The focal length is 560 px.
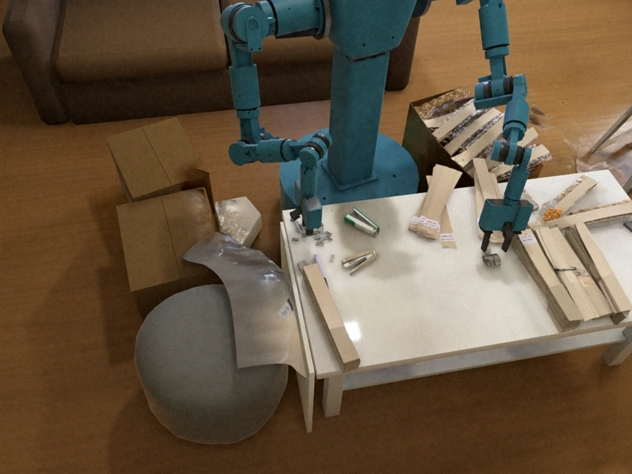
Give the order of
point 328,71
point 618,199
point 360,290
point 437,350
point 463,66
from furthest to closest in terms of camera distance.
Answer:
point 463,66 → point 328,71 → point 618,199 → point 360,290 → point 437,350

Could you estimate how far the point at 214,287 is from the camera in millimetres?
1756

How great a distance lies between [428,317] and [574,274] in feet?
1.568

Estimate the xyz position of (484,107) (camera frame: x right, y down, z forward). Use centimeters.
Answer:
(53.5, -41.0, 177.9)

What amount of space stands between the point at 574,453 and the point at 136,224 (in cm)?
168.2

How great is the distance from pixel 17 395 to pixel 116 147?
983 mm

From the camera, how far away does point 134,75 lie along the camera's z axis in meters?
2.628

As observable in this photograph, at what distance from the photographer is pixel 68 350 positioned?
2.024 m

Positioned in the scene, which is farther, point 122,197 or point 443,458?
point 122,197

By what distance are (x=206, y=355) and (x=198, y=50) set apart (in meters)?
1.594

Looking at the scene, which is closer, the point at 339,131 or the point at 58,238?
the point at 339,131

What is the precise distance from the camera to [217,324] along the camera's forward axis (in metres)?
1.647

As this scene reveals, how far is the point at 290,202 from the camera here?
2161 millimetres

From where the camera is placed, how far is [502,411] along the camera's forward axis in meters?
1.921

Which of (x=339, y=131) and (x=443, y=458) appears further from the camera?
(x=339, y=131)

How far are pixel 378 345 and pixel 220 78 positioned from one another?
5.657 ft

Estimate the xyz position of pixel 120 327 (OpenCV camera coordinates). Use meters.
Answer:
(-0.727, 0.336, 2.089)

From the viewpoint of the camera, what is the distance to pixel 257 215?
233.8 centimetres

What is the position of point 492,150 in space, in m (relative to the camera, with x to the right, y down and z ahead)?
(0.502, -0.246, 1.593)

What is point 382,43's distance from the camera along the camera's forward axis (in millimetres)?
1713

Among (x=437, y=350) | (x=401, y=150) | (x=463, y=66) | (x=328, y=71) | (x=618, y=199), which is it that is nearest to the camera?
(x=437, y=350)

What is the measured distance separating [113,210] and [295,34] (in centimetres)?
125.1

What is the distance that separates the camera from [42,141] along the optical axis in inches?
107.26
